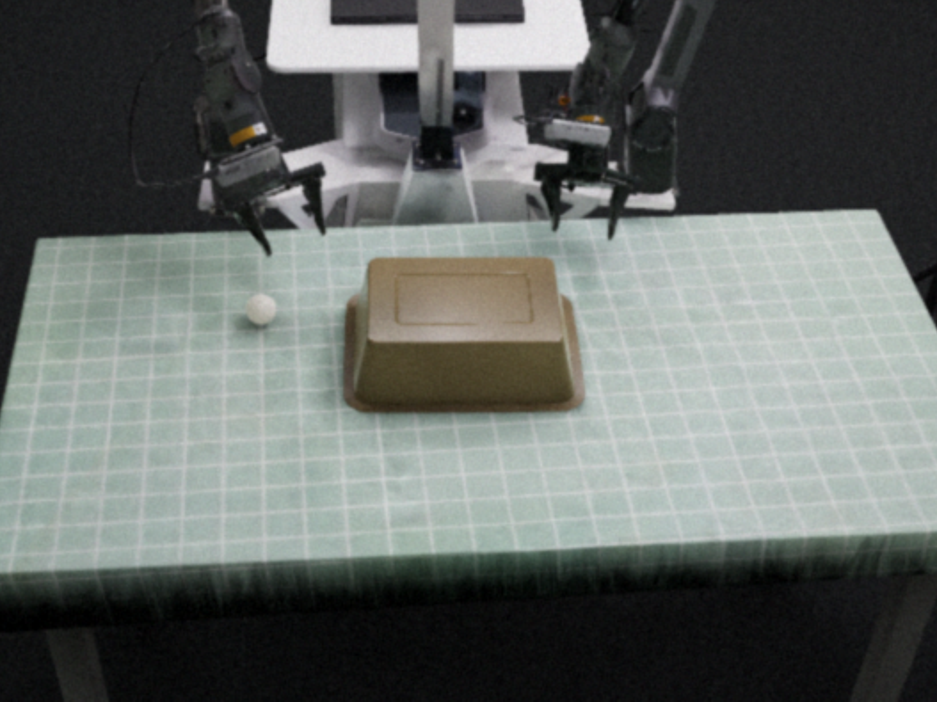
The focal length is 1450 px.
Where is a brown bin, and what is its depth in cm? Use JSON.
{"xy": [440, 338], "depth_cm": 178.5}
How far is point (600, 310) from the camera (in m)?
1.960
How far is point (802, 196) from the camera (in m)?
3.362
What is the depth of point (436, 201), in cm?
222.9
